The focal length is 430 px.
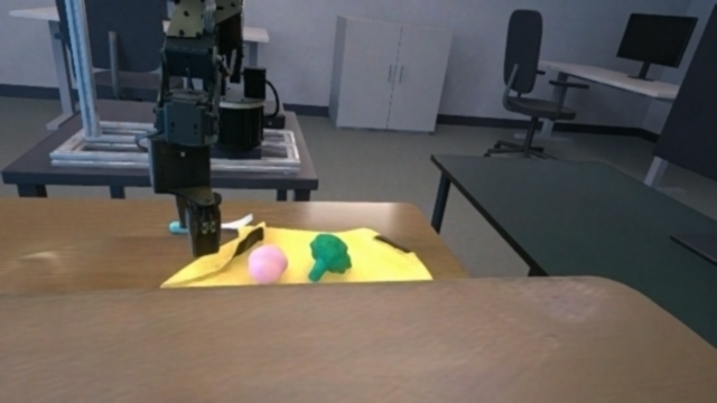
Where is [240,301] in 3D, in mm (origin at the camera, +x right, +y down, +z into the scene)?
(-67, 57, 248)

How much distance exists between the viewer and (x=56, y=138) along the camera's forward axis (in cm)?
77.8

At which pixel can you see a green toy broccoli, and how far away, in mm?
(335, 255), 475 mm

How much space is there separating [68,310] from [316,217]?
16.58 inches

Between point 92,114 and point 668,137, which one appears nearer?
point 92,114

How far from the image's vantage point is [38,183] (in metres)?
0.653

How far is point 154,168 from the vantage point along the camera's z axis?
1.160 ft

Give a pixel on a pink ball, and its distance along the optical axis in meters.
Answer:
(270, 263), 0.457 meters

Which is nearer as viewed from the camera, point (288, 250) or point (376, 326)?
point (376, 326)

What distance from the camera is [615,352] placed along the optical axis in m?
0.247

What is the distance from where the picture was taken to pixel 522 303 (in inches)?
10.99

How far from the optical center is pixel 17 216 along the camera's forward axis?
54.2 centimetres

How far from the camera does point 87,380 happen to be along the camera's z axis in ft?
0.620

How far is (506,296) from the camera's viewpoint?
11.22 inches

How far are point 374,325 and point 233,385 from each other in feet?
0.270

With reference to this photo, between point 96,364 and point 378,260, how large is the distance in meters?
0.377

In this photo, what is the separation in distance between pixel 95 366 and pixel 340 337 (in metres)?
0.114

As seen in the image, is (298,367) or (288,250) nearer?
(298,367)

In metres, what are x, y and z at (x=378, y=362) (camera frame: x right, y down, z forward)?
(0.010, 0.081, 0.219)
